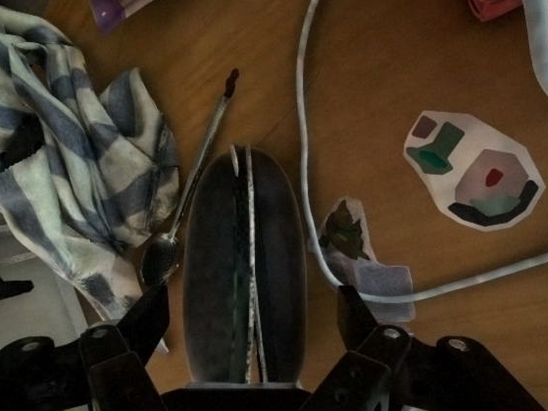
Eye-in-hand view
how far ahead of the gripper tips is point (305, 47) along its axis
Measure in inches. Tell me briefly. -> 1.1 inches in the pointing direction.
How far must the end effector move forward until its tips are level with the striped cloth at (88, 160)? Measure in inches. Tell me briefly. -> Looks like 3.3 inches.
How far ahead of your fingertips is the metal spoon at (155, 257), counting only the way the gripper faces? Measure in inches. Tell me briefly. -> Roughly 3.7 inches.
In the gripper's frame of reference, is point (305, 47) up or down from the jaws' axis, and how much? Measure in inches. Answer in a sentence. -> Move the gripper 4.9 inches up.
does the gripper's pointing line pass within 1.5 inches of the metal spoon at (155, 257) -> no
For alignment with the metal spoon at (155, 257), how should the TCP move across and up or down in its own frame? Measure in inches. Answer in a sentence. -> Move 3.4 inches left and 0.6 inches down.
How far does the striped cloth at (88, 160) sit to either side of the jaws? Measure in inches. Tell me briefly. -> 5.0 inches left.
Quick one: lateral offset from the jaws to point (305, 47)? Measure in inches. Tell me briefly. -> Just about 1.0 inches right.
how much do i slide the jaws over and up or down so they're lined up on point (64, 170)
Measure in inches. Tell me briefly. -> Roughly 5.8 inches left and 2.3 inches up.
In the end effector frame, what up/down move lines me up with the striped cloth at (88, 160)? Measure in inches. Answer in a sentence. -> Moving 2.6 inches up aligns it.
